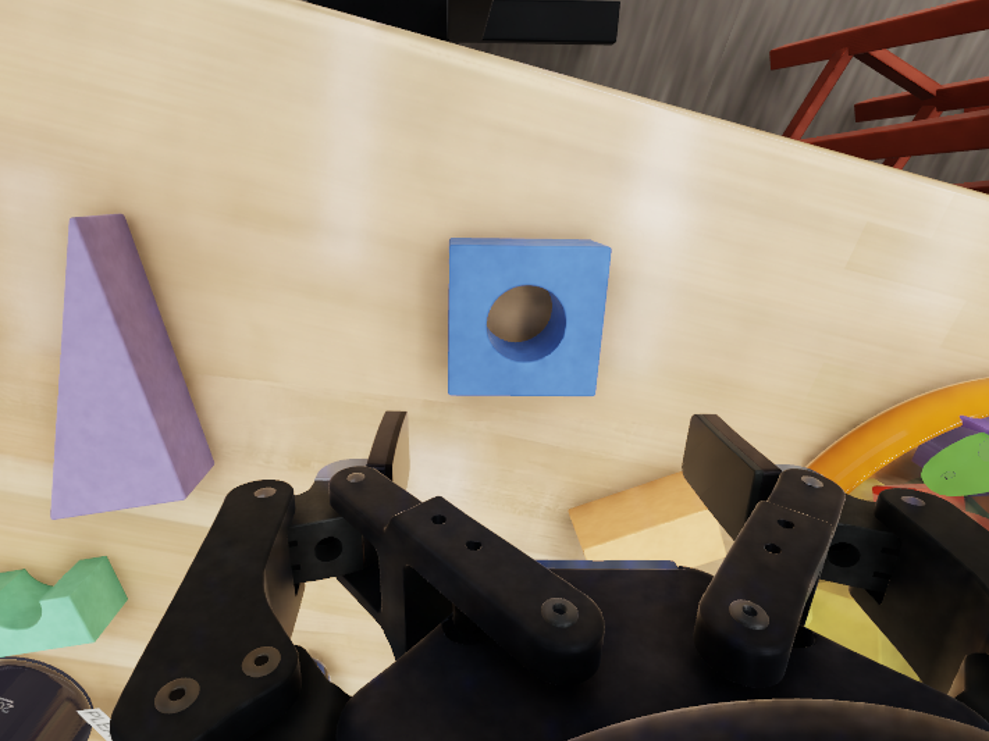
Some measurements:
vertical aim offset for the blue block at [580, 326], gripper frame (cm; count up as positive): 1.1
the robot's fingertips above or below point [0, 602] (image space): above
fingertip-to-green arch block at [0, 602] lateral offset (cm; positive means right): -30.5
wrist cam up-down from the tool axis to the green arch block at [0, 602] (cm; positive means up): -16.4
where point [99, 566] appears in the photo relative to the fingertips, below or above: below
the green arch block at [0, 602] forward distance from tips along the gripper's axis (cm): 9.0
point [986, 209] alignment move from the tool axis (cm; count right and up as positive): 24.7, 6.3
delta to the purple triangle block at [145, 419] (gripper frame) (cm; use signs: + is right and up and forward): -18.4, -3.6, 7.8
